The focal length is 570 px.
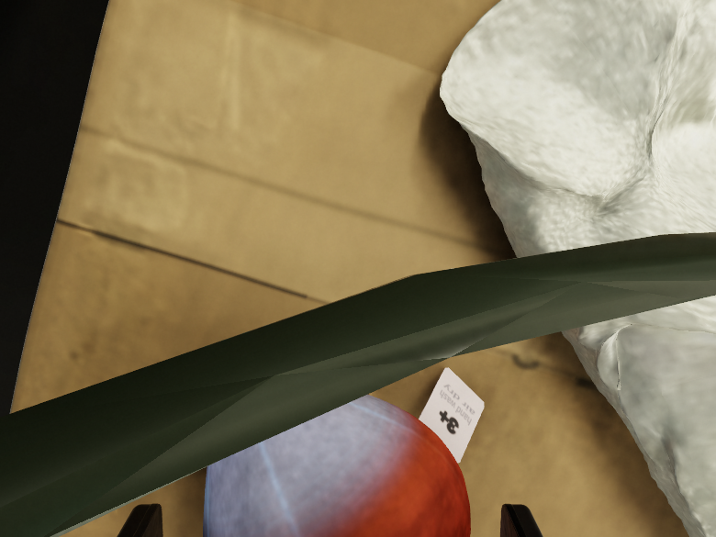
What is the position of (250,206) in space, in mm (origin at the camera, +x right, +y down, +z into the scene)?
(-32, -19, 170)

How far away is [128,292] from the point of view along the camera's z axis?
0.174m

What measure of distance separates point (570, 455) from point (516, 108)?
4.51 inches

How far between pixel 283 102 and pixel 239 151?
19 millimetres

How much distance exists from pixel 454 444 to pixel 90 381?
0.114m

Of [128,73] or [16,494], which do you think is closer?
[16,494]

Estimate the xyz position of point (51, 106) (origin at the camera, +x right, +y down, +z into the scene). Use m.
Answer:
(-0.224, -0.119, 0.410)

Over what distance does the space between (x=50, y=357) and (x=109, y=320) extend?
0.023 m

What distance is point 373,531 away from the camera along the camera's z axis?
12.1cm

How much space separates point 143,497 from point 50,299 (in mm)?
72

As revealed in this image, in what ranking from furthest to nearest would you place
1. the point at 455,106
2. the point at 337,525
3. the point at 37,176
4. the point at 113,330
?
the point at 37,176 → the point at 113,330 → the point at 455,106 → the point at 337,525

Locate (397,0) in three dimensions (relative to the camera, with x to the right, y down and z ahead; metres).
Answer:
(0.011, -0.075, 0.158)

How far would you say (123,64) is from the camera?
0.521 ft

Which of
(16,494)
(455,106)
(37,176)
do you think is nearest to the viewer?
(16,494)

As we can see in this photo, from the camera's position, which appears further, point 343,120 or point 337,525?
point 343,120

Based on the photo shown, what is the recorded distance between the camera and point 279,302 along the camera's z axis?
17.7 centimetres

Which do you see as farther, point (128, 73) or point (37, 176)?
point (37, 176)

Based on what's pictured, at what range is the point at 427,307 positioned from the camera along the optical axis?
0.082ft

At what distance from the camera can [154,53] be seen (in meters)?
0.159

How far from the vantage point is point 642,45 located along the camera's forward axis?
140 millimetres

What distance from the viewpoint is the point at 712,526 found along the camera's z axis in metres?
0.171

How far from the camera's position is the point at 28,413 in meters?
0.017

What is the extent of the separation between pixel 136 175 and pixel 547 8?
0.411ft
